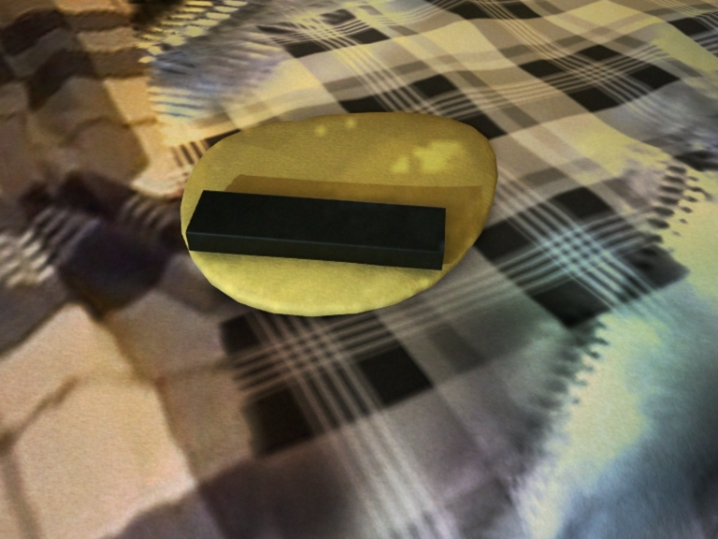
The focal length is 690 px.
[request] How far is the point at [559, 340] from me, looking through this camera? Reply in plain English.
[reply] From the look of it, the point at [559, 340] is 41.2 centimetres from the camera.
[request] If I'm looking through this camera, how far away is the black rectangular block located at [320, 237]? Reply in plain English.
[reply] The estimated depth of the black rectangular block located at [320, 237] from the camera is 44.6 centimetres.
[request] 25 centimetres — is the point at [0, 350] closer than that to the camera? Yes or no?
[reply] No.
